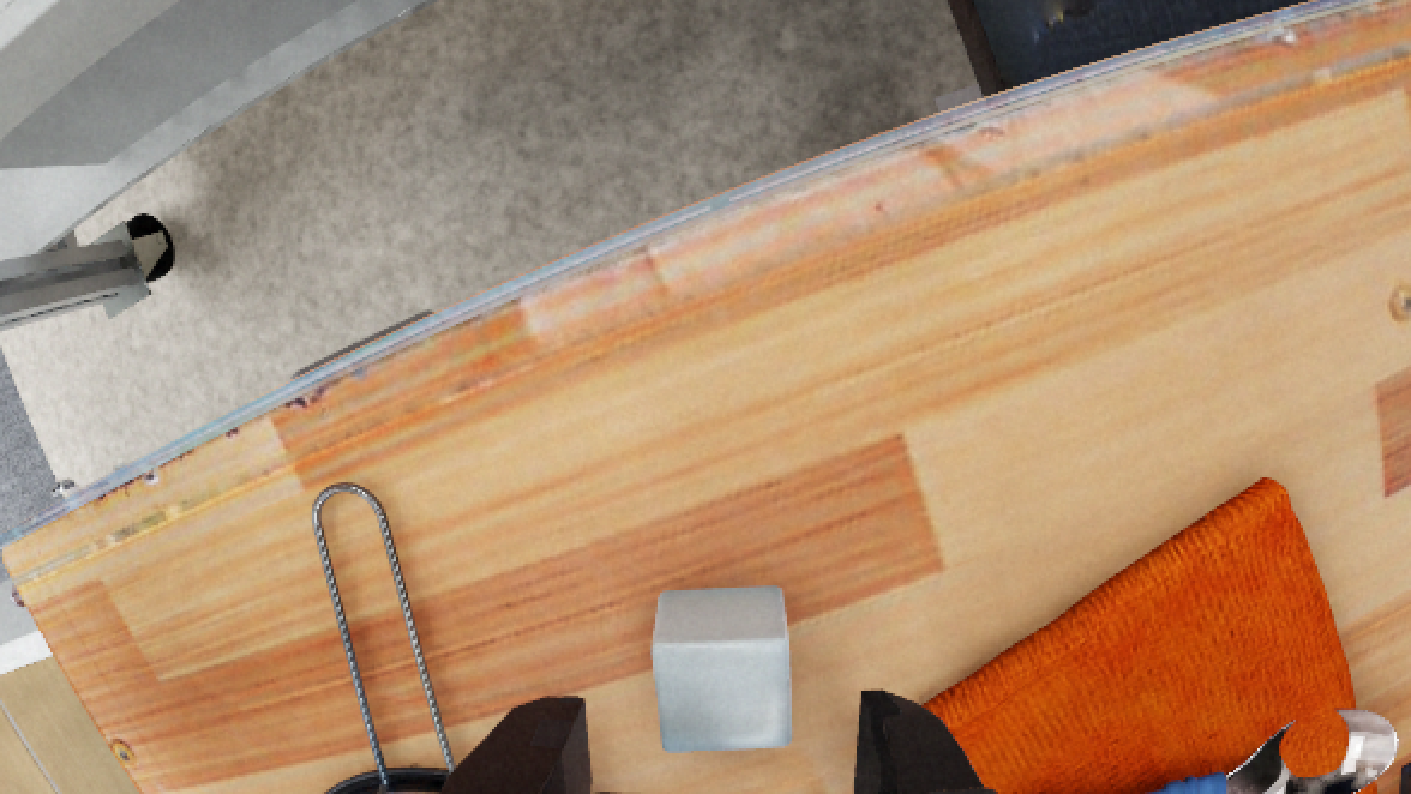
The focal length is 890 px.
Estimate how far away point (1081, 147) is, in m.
0.153
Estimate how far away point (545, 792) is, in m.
0.122
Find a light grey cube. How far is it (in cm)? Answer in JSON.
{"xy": [711, 708], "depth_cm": 15.5}
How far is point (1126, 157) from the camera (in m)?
0.153
